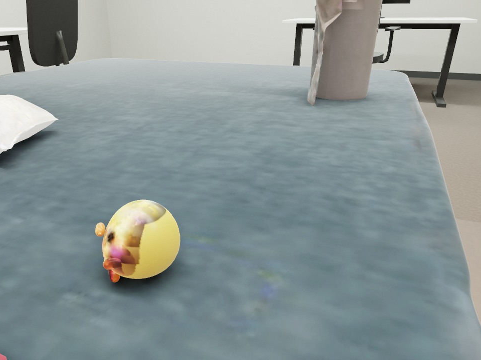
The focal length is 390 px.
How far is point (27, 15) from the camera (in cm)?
202.7
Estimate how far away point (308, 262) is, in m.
0.192
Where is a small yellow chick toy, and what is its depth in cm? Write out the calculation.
Position in the image: (136, 234)
Edge pixels: (102, 248), (178, 230)
Apparent size = sqrt((178 - 102)^2 + (248 - 230)^2) = 78 px
True size: about 3.5 cm
Distance = focal length * true size / apparent size = 390 * 3.5 / 78 = 17.5 cm
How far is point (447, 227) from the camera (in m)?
0.219
